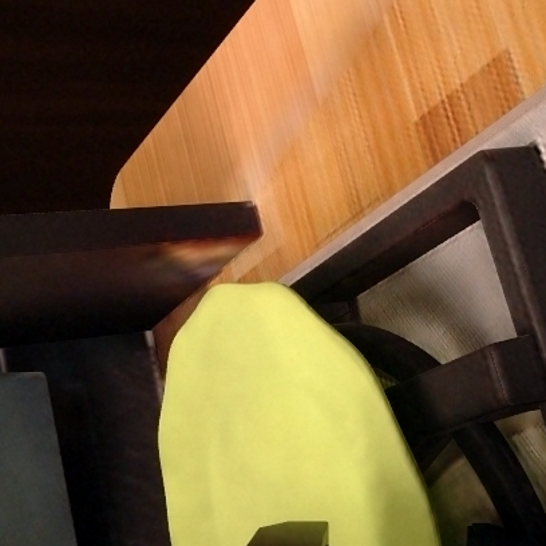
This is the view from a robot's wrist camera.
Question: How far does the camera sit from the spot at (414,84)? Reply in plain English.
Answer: I'd estimate 20.5 centimeters.

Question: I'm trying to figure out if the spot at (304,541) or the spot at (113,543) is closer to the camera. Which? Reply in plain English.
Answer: The spot at (304,541) is nearer the lens.

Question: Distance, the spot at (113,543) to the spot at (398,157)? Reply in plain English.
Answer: Looks like 15.5 centimeters.

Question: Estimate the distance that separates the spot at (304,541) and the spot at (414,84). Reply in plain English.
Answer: That's roughly 10.2 centimeters.

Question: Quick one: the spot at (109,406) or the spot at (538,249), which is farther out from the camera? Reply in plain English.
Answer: The more distant is the spot at (109,406).

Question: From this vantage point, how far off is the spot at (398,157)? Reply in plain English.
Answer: I'd estimate 21.1 centimeters.

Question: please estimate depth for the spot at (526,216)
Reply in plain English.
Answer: 15.5 centimeters.

